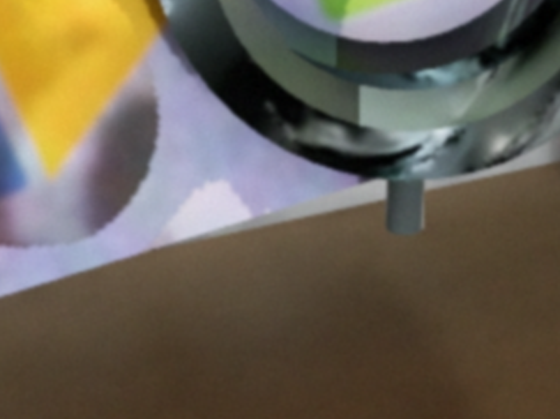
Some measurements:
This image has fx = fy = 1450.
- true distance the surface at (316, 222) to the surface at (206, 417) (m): 0.073
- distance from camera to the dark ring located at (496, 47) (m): 0.180
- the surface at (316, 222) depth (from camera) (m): 0.320
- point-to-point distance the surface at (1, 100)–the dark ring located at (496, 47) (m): 0.065
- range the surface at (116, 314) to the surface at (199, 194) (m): 0.111
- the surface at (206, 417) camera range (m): 0.260
